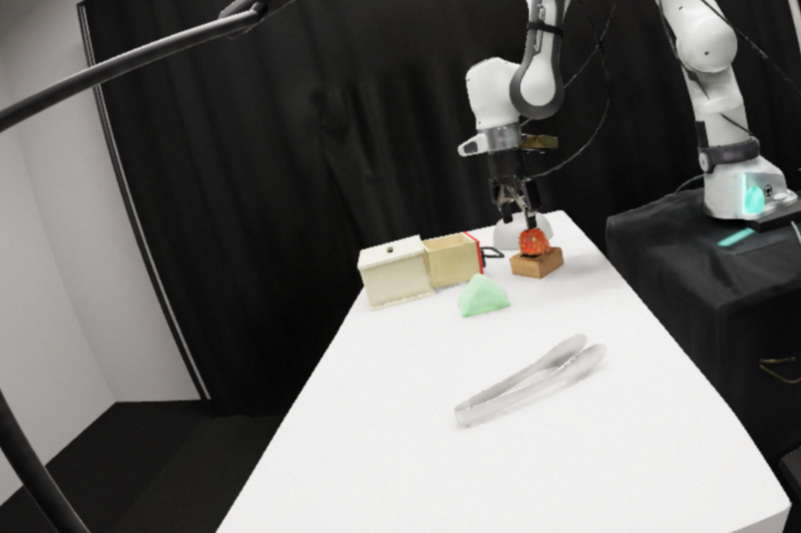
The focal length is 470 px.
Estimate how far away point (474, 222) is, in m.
1.682
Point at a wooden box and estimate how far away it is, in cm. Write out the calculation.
Position in the image: (384, 267)
Edge pixels: (362, 282), (424, 266)
Span in pixels = √((424 − 362)² + (282 − 266)²) = 64 px
Actual span ≈ 13.9 cm
Distance from the camera = focal length × actual span / span in pixels = 470 × 13.9 / 64 = 102.1 cm
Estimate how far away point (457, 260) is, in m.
1.030
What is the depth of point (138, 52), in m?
0.330
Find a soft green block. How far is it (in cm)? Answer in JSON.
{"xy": [479, 299], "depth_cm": 84.9}
